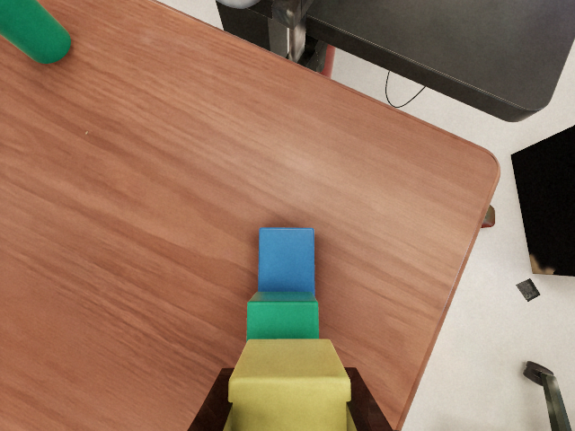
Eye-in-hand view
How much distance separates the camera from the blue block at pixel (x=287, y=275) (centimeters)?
13.7cm
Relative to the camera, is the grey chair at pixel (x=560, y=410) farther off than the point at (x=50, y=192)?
yes
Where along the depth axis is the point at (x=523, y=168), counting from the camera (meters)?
0.893m
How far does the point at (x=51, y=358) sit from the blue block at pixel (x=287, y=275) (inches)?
5.5in
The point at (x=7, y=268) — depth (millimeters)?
153mm
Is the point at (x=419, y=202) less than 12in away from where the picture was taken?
yes
